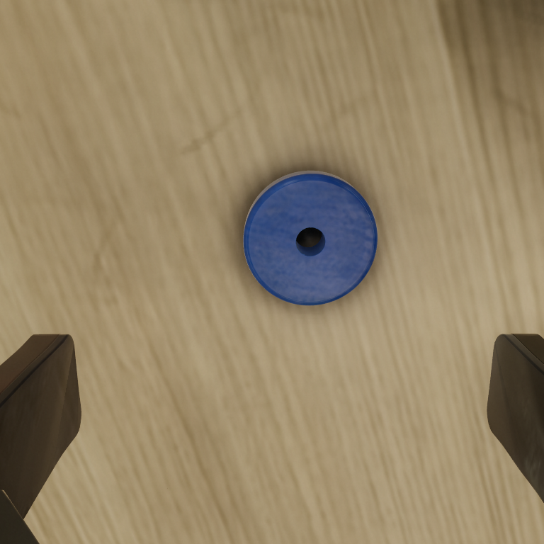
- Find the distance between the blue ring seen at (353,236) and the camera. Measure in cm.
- The blue ring seen at (353,236) sits about 16.2 centimetres away.
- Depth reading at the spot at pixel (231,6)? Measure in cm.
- Around 15.4 centimetres.
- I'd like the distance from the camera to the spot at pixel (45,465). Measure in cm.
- Depth: 10.3 centimetres.
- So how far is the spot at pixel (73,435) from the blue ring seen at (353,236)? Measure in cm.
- The distance is about 8.8 centimetres.
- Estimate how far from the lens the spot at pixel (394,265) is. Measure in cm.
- Looks like 17.5 centimetres.
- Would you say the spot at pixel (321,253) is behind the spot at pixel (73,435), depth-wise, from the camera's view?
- Yes.
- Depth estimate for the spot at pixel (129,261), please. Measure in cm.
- That's 17.3 centimetres.
